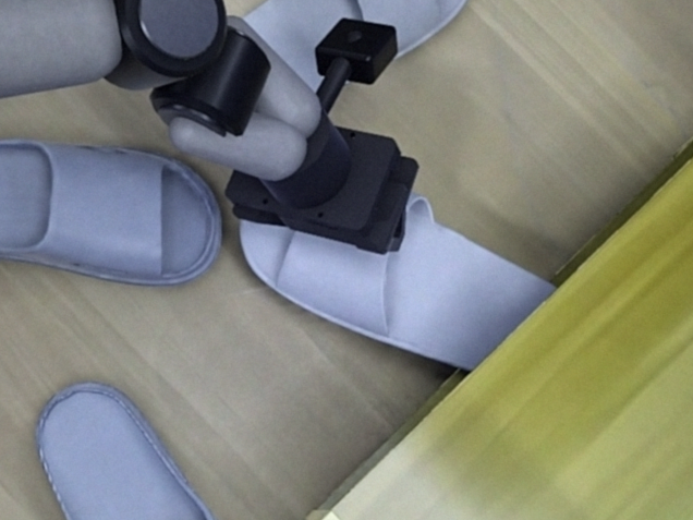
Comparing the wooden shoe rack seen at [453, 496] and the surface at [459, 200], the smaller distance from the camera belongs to the wooden shoe rack seen at [453, 496].
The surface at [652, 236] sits 740 millimeters from the camera.
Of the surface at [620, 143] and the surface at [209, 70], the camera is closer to the surface at [209, 70].
